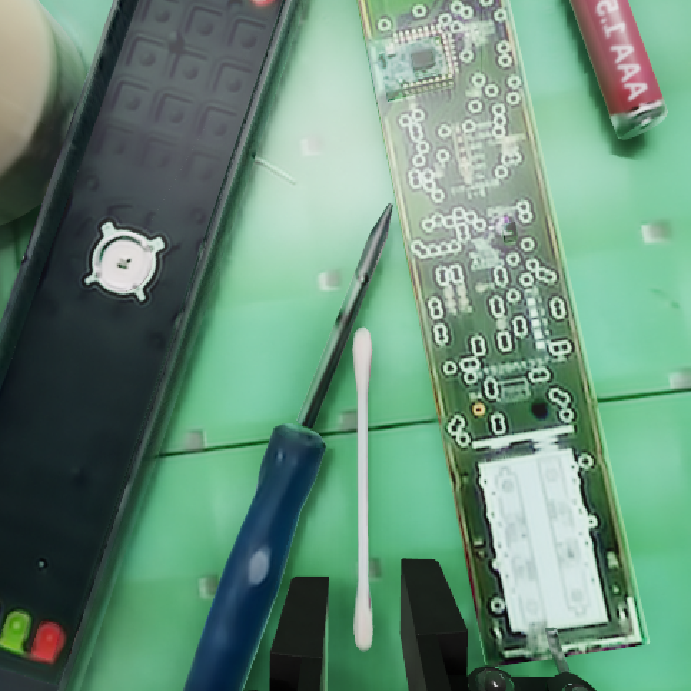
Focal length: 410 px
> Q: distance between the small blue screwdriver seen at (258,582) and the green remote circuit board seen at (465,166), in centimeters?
approximately 10.8 cm
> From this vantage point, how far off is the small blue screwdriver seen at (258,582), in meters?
approximately 0.095 m
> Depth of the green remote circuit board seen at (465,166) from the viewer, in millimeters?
approximately 99 mm
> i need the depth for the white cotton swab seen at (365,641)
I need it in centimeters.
approximately 9.8 cm
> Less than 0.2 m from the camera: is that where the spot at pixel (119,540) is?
yep
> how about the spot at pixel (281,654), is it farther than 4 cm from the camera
yep
